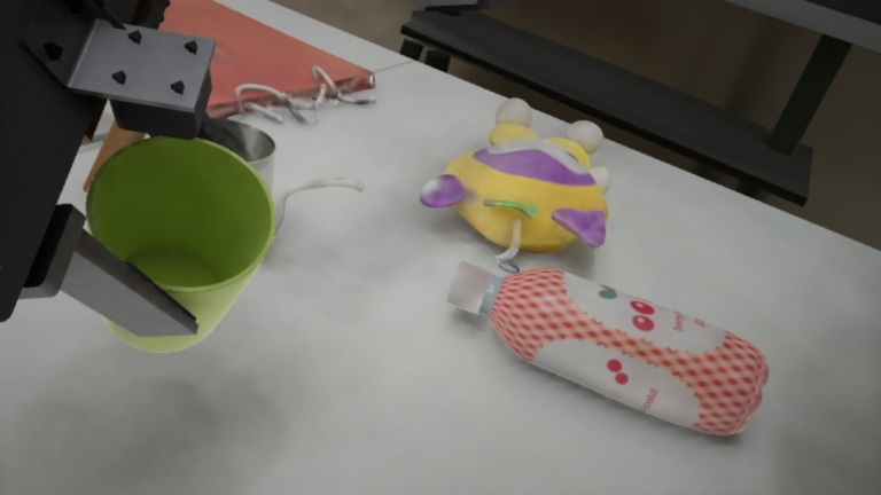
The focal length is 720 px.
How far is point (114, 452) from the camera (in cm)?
34.6
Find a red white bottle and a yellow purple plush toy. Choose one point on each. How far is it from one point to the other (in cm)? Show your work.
Red white bottle: at (529, 307), depth ≈ 45.4 cm
Yellow purple plush toy: at (547, 188), depth ≈ 57.2 cm
Difference across the image ≈ 8.9 cm
Depth difference = 57.2 − 45.4 = 11.8 cm
Total distance = √(difference across the image² + depth difference²) = √(8.9² + 11.8²) = 14.8 cm
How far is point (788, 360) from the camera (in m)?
0.57
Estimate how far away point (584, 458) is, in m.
0.42
